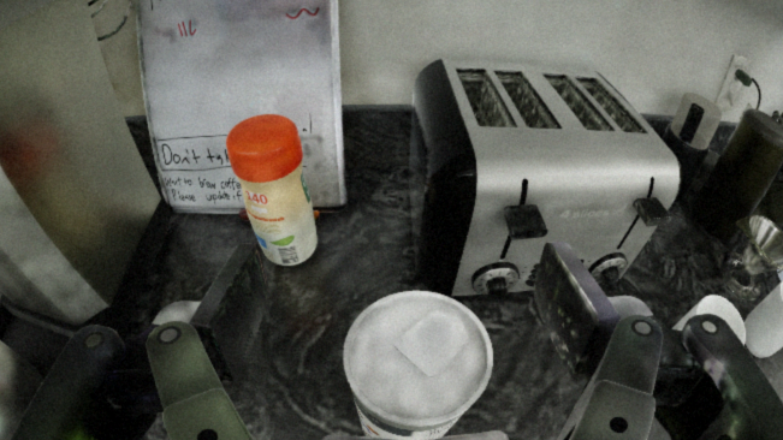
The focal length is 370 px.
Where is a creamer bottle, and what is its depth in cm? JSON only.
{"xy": [292, 241], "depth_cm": 38.8}
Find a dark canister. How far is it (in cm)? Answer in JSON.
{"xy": [740, 170], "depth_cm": 37.3}
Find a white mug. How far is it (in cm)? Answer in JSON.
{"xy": [761, 339], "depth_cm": 25.5}
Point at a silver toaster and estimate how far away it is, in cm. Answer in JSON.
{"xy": [470, 123], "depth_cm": 32.3}
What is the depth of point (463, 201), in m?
0.29
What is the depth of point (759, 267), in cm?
31.5
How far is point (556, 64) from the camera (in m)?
0.48
